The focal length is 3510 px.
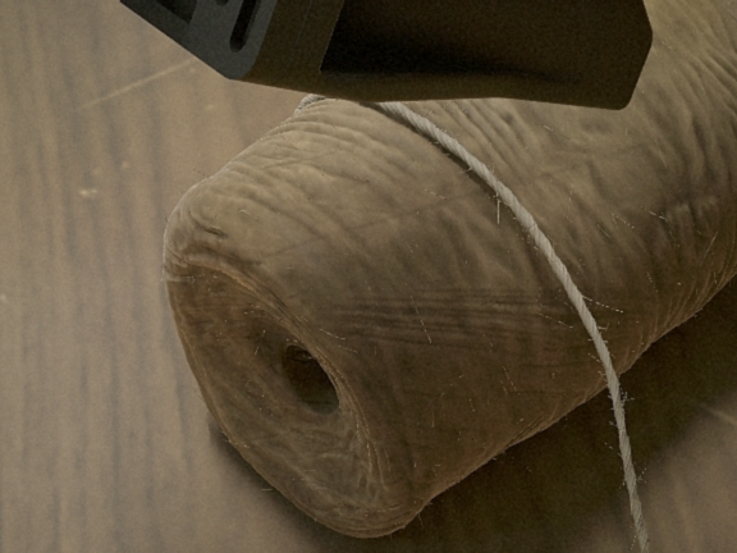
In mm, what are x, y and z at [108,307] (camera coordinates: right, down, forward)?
(-50, 6, 670)

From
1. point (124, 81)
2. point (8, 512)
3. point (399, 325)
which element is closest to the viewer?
point (399, 325)

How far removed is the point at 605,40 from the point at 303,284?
0.101 meters

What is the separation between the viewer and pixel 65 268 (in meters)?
0.680

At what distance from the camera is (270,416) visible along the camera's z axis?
62.1 centimetres

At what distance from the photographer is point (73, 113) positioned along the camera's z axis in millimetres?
715

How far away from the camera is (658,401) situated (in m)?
0.643

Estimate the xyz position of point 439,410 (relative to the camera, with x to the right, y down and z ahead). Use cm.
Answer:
(1.2, 2.2, 58.7)

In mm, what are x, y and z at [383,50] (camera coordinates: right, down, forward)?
(2, -30, 468)

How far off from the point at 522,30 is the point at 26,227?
22.5 cm

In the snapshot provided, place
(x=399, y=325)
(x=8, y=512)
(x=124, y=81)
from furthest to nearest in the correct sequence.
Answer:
(x=124, y=81) → (x=8, y=512) → (x=399, y=325)

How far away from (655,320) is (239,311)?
0.075 metres

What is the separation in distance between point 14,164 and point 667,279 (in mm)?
152

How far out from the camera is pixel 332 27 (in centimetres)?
44.0

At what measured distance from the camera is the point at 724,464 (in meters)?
0.630

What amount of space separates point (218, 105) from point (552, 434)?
0.389ft

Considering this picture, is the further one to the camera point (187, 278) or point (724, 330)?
point (724, 330)

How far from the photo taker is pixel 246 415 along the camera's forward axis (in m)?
0.625

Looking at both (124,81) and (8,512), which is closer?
(8,512)

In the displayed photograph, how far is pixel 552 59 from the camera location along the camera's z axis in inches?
19.30

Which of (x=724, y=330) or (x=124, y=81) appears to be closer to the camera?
(x=724, y=330)

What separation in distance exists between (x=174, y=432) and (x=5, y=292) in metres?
0.053

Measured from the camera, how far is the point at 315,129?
0.605 metres
